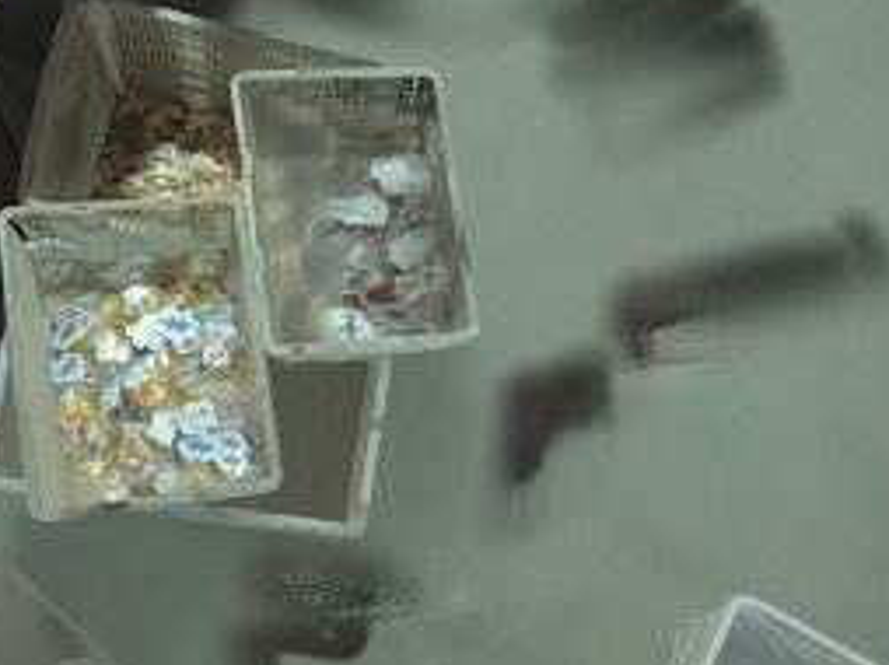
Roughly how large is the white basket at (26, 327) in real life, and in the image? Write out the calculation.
Physical size ≈ 47.7 cm
Edge pixels: (119, 200), (156, 506)
Apparent size = √((156 − 119)² + (506 − 200)²) = 308 px
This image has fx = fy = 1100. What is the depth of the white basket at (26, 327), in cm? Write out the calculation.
Distance = focal length × physical size ÷ apparent size = 1100 × 47.7 ÷ 308 = 170.4 cm
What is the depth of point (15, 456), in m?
1.86
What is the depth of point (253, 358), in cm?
173.4
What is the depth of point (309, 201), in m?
1.91
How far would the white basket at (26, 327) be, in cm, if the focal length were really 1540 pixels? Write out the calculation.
Distance = focal length × physical size ÷ apparent size = 1540 × 47.7 ÷ 308 = 238.5 cm
